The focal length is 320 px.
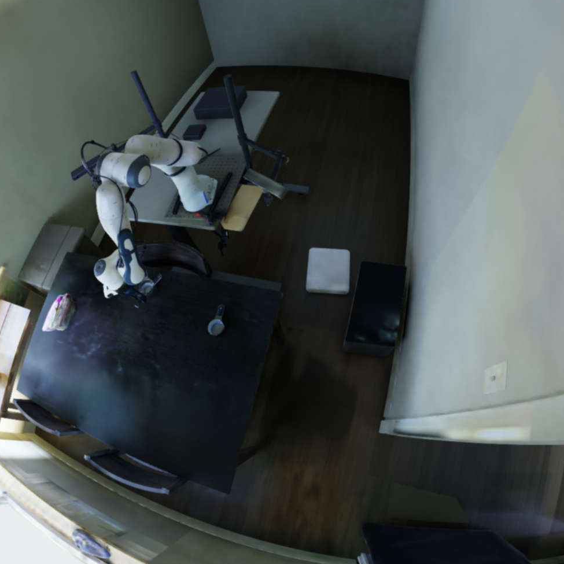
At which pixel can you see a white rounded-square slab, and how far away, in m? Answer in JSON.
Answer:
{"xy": [321, 279], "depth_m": 2.206}

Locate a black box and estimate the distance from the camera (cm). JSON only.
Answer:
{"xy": [376, 299], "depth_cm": 184.3}

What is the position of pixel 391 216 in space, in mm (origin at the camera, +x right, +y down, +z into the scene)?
(879, -545, 2451)

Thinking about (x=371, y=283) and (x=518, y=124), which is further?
(x=371, y=283)

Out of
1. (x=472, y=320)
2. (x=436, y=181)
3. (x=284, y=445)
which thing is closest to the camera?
(x=472, y=320)

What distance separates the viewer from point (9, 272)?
5.652 ft

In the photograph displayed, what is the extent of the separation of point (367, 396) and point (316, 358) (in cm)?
41.2

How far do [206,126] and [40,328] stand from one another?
1.604m

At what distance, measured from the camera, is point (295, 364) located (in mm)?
2031

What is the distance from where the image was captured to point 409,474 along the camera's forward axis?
5.386ft

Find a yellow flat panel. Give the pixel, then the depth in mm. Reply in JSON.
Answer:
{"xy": [244, 201], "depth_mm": 1536}

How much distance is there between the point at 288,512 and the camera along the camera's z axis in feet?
5.317

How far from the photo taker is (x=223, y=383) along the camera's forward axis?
128.0 centimetres

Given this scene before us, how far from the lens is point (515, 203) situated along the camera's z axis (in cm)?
69.5

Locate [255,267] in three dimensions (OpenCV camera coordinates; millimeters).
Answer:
(-193, -108, 2366)

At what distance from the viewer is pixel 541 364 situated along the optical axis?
47.2 cm

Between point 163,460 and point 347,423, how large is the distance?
1157 mm

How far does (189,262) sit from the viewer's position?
1.534m

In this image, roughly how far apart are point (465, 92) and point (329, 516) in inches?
97.22

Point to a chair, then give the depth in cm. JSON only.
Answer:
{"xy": [101, 461], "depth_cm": 108.9}

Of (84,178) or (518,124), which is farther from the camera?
(84,178)
